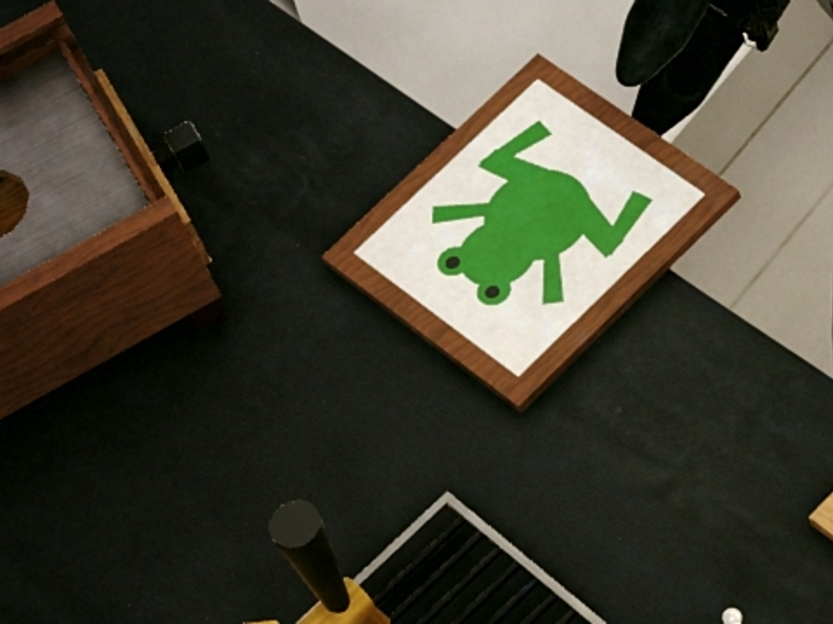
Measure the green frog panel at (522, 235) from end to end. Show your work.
True span ≈ 14.3 cm
Endpoints: (420, 336), (639, 121)
Span in the image = sqrt((639 - 420)^2 + (336 - 121)^2) = 307 px
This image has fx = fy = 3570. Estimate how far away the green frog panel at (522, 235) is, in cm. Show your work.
Distance = focal length * true span / span in the image = 3570 * 14.3 / 307 = 166.3 cm
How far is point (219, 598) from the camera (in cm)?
154.0
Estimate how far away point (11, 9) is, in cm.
175.0
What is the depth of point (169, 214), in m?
1.547
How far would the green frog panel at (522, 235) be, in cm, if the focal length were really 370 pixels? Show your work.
Distance = focal length * true span / span in the image = 370 * 14.3 / 307 = 17.2 cm
